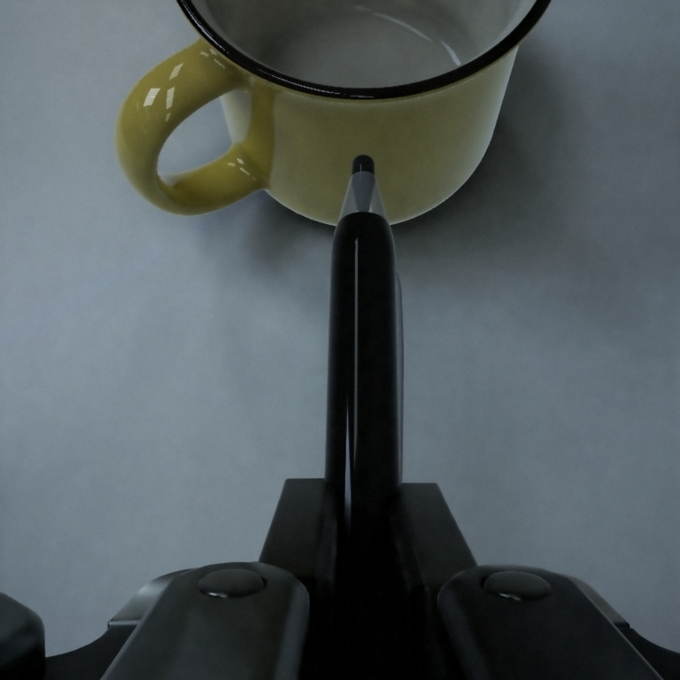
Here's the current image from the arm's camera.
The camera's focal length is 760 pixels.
[request] If I'm looking through this camera, how far away is the spot at pixel x=600, y=321?
1: 242mm
2: 506mm
3: 1059mm
[reply] 1
[request] How far does the spot at pixel x=466, y=546 lie from the point of view of this shot?
1: 155mm
2: 109mm
3: 220mm
4: 76mm
[reply] 4
[request] Let me know the depth of the spot at pixel x=660, y=359.
1: 628mm
2: 387mm
3: 147mm
4: 238mm
[reply] 4
[request] How far are the spot at pixel x=75, y=537 and the spot at pixel x=419, y=424 from each other?
1: 109mm
2: 69mm
[reply] 1
[request] Where along the depth axis is the spot at pixel x=518, y=526, counting from the camera?
1: 225mm
2: 76mm
3: 131mm
[reply] 1
[request] How far away from the viewer does the spot at pixel x=75, y=537 sit?
1: 79mm
2: 134mm
3: 226mm
[reply] 3
